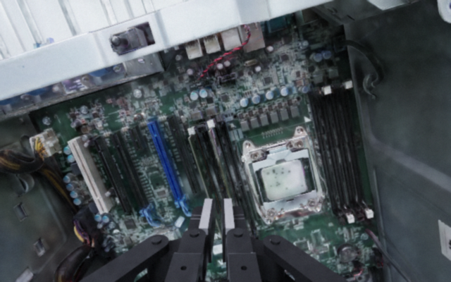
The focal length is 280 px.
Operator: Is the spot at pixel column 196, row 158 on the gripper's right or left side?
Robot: Left.
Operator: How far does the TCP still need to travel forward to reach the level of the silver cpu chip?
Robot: About 114 millimeters.
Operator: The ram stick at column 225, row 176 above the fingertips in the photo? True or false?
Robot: True.
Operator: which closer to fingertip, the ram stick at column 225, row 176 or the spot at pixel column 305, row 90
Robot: The ram stick at column 225, row 176.
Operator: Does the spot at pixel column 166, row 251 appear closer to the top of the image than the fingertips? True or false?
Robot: False.
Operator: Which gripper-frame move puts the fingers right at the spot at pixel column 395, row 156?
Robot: 155 millimeters to the right; 16 millimeters up; 73 millimeters forward.
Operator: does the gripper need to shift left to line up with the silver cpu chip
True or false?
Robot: False.
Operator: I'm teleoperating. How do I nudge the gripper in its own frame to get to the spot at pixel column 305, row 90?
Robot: 83 millimeters to the right; 69 millimeters up; 115 millimeters forward.
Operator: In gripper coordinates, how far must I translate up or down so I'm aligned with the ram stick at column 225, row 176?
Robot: 14 millimeters down.
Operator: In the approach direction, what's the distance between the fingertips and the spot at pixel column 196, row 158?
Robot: About 90 millimeters.
